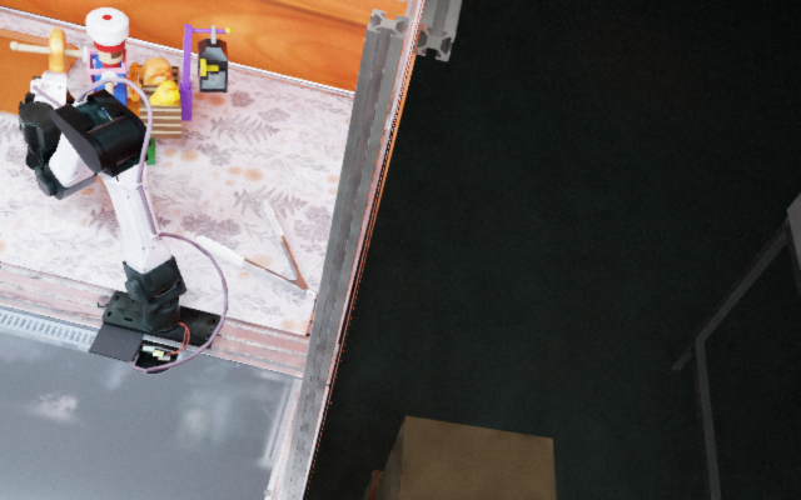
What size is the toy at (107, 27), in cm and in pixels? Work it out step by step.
Real size ≈ 8.2 cm
Edges: (107, 7), (107, 52)
Size in the image = 52 - 7 = 45 px
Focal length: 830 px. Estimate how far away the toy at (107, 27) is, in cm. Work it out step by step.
Distance = focal length * real size / size in the image = 830 * 8.2 / 45 = 151.2 cm
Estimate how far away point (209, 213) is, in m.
1.705
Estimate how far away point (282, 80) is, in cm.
205.0
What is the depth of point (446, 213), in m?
2.904
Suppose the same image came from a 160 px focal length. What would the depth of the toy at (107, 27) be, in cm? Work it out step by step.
Distance = focal length * real size / size in the image = 160 * 8.2 / 45 = 29.2 cm
